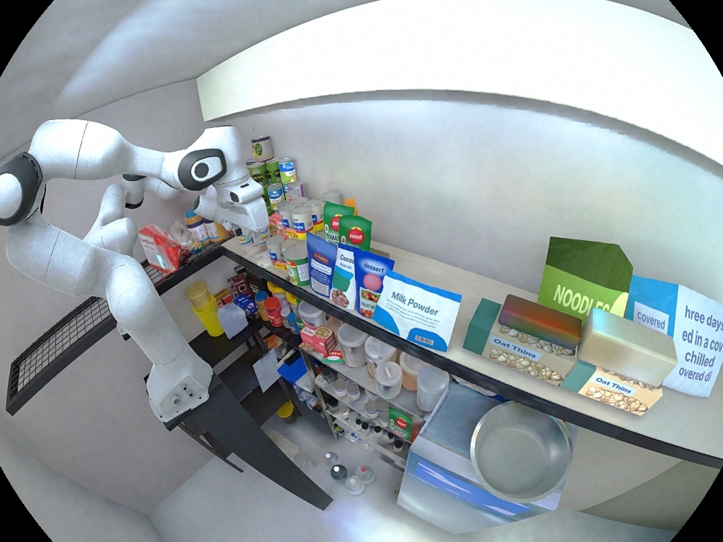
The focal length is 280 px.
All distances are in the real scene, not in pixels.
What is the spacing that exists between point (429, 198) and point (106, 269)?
3.206 ft

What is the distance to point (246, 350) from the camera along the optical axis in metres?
2.179

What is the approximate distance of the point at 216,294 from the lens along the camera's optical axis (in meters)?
1.807

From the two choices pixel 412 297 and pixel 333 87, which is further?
pixel 333 87

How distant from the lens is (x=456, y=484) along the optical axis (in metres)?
0.754

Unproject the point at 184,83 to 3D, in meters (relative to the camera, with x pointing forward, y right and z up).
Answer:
(1.132, -1.004, 1.067)

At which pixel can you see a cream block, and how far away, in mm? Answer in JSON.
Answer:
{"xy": [627, 359], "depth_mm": 414}

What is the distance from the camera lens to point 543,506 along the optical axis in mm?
533

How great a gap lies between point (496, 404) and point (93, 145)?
1.325 meters

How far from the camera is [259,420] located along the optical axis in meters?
2.108

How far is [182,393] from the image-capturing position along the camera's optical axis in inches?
22.62

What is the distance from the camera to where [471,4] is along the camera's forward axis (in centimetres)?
41.5

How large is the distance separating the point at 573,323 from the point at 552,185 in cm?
40.2

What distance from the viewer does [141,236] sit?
3.696 feet

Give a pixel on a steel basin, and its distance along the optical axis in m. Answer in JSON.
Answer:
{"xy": [542, 448], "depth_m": 0.692}

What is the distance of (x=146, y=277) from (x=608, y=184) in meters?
1.149

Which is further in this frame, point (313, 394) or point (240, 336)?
point (313, 394)

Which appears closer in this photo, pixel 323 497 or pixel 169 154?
pixel 169 154

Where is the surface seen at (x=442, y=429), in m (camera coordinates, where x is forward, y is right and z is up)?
(0.841, 0.278, -0.545)
